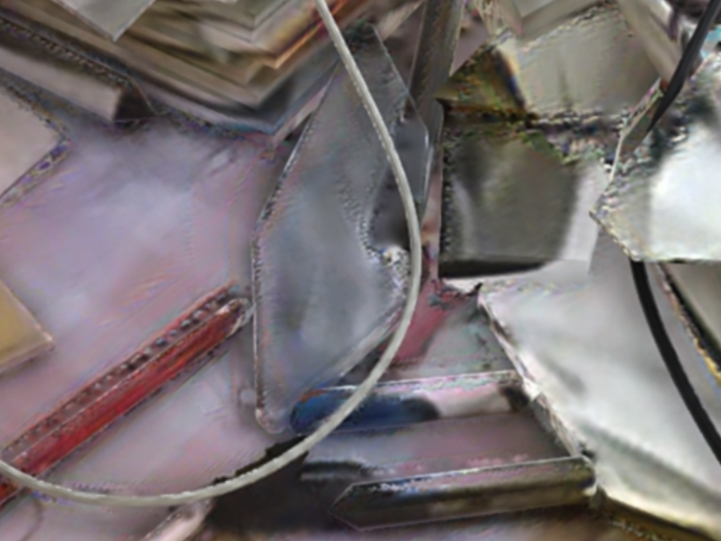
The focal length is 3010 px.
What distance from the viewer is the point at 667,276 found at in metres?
0.832

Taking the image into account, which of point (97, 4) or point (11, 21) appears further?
point (11, 21)

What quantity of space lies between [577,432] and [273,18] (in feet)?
0.523

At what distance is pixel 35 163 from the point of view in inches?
34.07

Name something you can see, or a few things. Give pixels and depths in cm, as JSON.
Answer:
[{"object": "black pen", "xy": [552, 478], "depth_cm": 77.1}, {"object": "red pencil", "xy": [60, 442], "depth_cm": 78.1}]

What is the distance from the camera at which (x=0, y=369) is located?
0.803 m

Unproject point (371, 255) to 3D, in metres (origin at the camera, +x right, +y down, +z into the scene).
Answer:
(0.003, -0.004, 0.822)

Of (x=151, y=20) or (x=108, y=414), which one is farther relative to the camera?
(x=151, y=20)

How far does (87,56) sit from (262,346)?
13.4 centimetres

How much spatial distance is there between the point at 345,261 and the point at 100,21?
9.3cm

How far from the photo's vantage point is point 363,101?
84.3 centimetres

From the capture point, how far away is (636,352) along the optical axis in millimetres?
810

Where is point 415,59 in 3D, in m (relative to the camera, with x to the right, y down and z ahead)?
(0.016, -0.062, 0.889)

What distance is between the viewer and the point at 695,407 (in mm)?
785

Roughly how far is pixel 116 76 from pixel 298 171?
0.221 ft

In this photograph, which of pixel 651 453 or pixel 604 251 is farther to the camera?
pixel 604 251

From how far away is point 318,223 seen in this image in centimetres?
83.1

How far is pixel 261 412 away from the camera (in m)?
0.779
